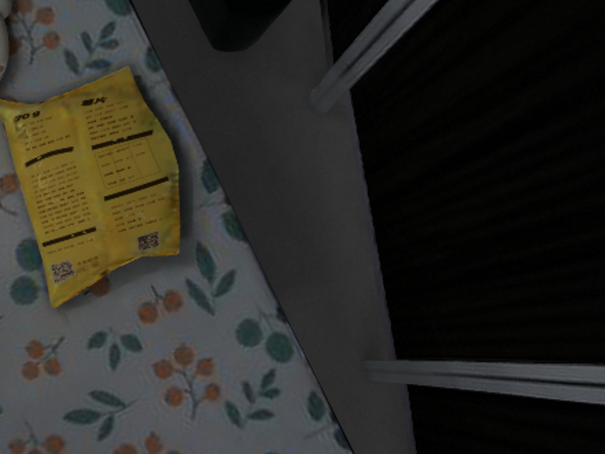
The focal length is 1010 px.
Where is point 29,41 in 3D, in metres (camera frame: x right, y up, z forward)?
(-0.310, 0.210, 1.126)

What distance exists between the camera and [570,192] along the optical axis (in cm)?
106.0

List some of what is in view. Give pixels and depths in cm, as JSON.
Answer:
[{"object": "yellow snack bag", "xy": [67, 178], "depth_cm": 107.9}]

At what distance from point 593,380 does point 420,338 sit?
21.30 inches

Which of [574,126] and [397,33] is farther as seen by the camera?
[397,33]

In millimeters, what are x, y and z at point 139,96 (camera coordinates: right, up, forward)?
(-184, 147, 1122)

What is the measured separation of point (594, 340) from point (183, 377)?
17.42 inches

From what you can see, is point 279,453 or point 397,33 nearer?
point 279,453

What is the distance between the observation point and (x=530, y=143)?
44.45 inches

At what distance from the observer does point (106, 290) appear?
1.11 m

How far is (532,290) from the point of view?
118.3cm

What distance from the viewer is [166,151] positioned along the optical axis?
1111 millimetres

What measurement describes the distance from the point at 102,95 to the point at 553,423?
25.55 inches

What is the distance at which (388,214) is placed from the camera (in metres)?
1.66

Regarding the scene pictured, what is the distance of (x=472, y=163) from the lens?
4.233ft

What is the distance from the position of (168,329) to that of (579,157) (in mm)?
477

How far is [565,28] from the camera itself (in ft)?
3.32

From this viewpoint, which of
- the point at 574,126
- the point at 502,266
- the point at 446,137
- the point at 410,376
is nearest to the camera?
the point at 574,126
